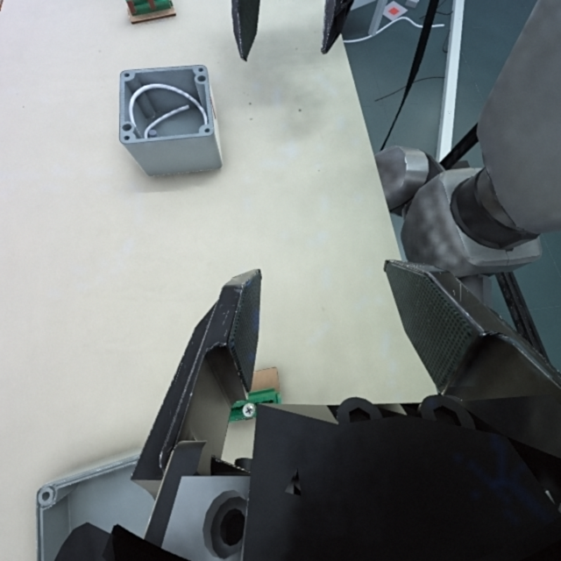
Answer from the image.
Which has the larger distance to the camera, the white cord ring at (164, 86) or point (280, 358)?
The white cord ring at (164, 86) is further away.
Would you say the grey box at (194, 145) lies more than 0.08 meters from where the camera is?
yes
